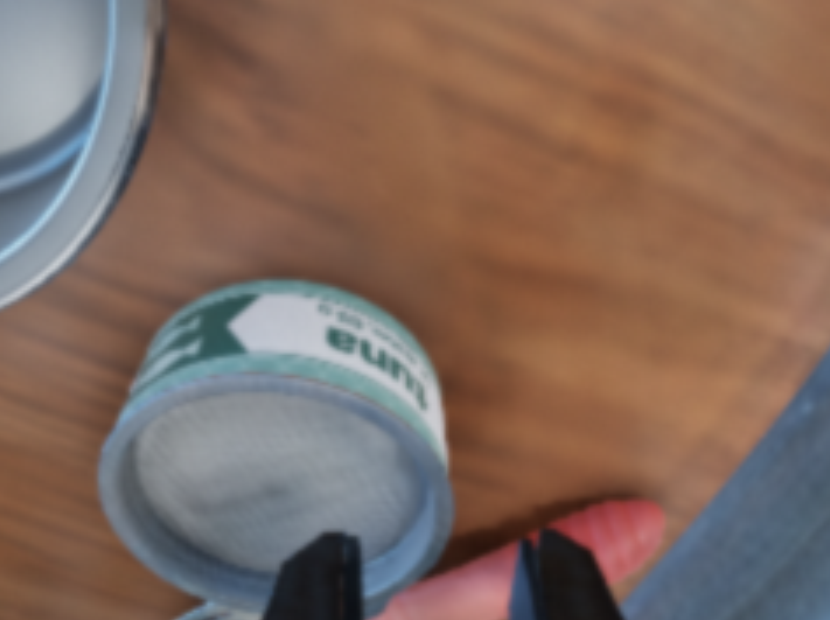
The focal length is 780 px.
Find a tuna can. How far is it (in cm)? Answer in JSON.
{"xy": [288, 376], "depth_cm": 11.9}
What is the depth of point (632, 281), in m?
0.148
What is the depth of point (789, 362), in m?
0.158
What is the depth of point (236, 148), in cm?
13.5
